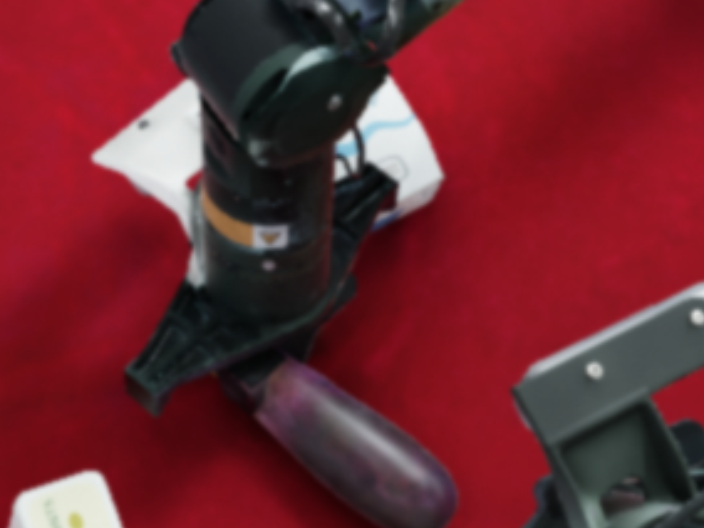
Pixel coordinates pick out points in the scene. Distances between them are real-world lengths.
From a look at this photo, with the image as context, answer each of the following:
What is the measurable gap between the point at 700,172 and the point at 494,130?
0.381 ft

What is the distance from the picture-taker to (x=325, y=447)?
37.77 inches

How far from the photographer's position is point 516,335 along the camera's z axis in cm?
104.2

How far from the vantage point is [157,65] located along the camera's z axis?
1.049 meters

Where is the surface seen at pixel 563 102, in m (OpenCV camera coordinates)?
(0.115, -0.088, 1.096)

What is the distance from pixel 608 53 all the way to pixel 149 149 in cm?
32.1

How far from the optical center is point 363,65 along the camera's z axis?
0.749 metres

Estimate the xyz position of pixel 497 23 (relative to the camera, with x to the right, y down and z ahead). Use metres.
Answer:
(0.080, -0.133, 1.104)

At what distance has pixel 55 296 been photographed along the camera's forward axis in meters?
0.993

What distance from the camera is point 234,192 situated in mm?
821

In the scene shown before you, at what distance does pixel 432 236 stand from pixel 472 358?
0.068 meters

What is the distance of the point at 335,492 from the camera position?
3.181 ft

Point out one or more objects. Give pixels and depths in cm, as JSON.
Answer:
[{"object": "eggplant", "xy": [335, 454], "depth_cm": 95.8}]

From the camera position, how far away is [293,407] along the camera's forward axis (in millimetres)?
963
